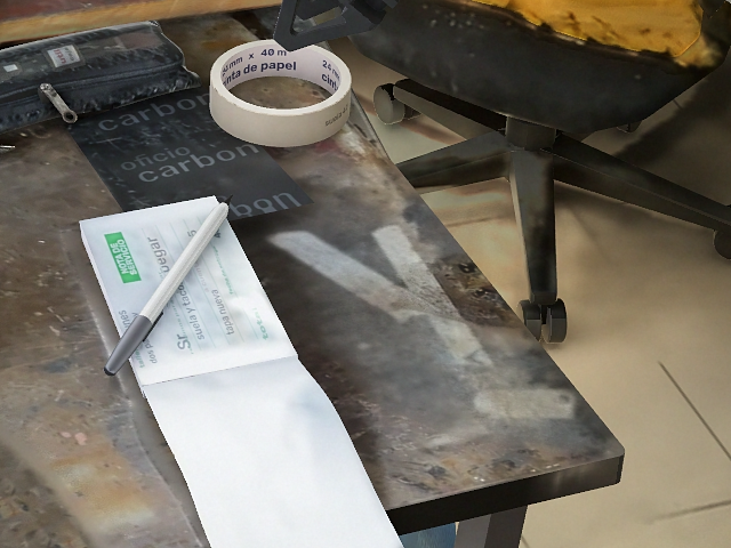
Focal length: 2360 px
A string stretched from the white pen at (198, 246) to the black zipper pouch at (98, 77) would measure 0.19 m.
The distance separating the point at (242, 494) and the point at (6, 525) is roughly 0.13 m.
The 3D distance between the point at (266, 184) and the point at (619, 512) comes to 1.52 m.
